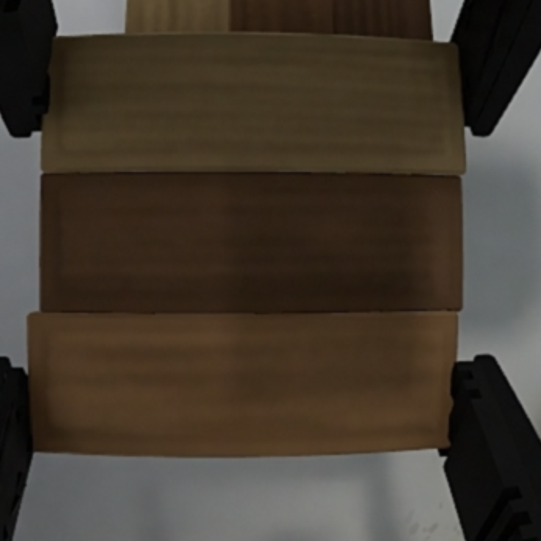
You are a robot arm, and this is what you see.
[INFO] the brown wooden block at pixel x=405, y=268 longest dimension (cm): 6.6
[INFO] the reddish-brown wooden block at pixel x=347, y=399 width across (cm): 2.2
[INFO] true width of the brown wooden block at pixel x=405, y=268 (cm): 2.1
